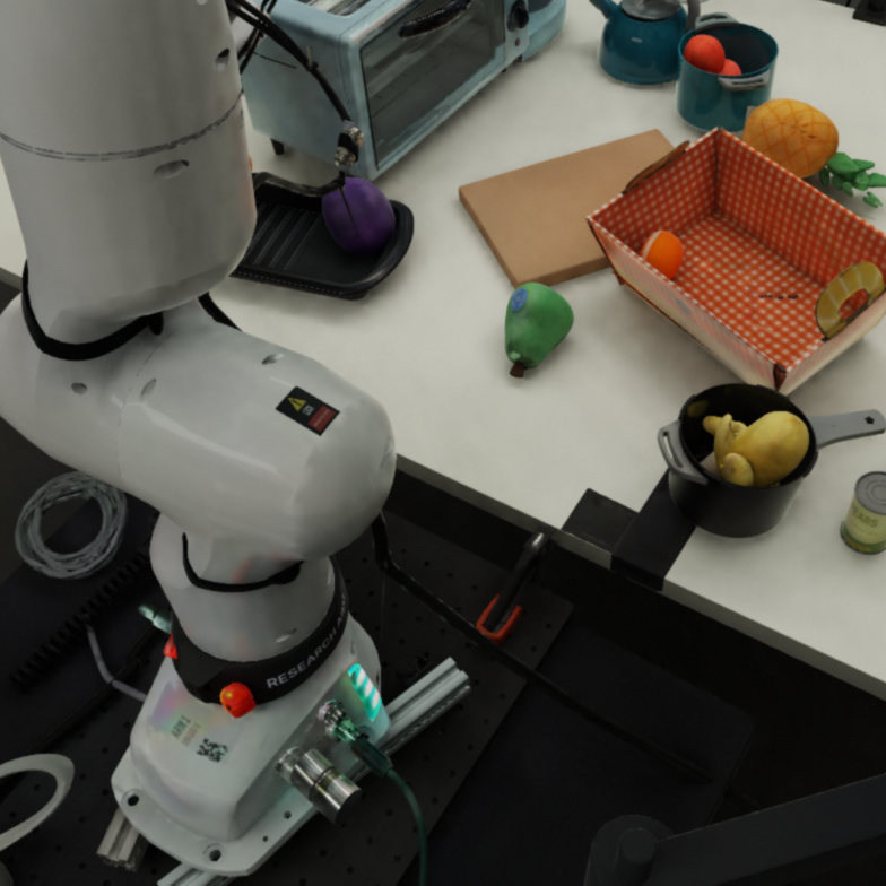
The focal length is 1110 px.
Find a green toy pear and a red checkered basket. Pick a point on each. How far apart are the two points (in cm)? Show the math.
Green toy pear: at (531, 309), depth ≈ 105.8 cm
Red checkered basket: at (776, 252), depth ≈ 113.8 cm
Offset across the image ≈ 26.3 cm
Depth offset = 113.8 - 105.8 = 8.0 cm
Straight-line distance = sqrt(offset across the image^2 + depth offset^2) = sqrt(26.3^2 + 8.0^2) = 27.5 cm
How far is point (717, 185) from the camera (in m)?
1.157
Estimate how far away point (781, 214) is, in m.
1.102
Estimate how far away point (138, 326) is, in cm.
58.2
